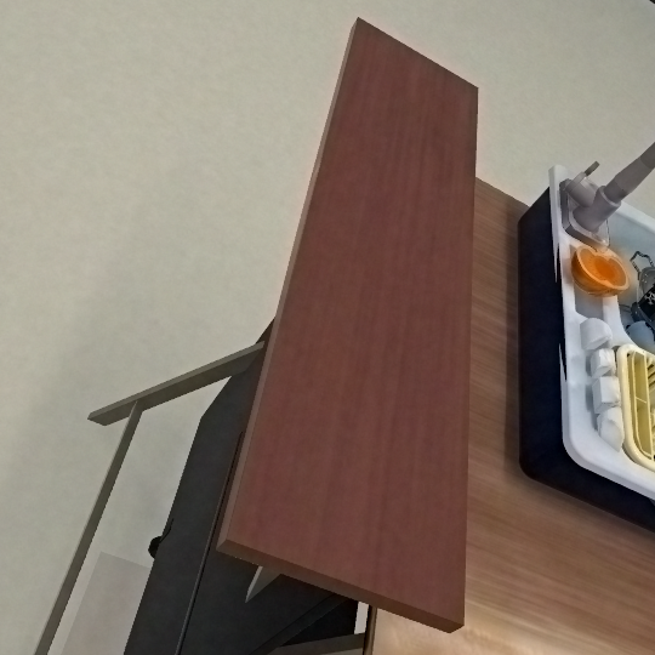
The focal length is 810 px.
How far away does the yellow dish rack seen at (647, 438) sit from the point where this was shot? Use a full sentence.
The depth at the yellow dish rack seen at (647, 438) is 26 in.
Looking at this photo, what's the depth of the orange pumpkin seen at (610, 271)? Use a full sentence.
Looking through the camera, the orange pumpkin seen at (610, 271) is about 29 in away.
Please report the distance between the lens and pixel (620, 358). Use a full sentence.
Seen from the camera, pixel (620, 358) lies at a depth of 28 in.
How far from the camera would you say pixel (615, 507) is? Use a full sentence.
The distance from the camera to pixel (615, 507) is 27 in.
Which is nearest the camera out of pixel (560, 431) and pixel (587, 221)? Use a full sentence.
Looking at pixel (560, 431) and pixel (587, 221), the camera sits closer to pixel (560, 431).
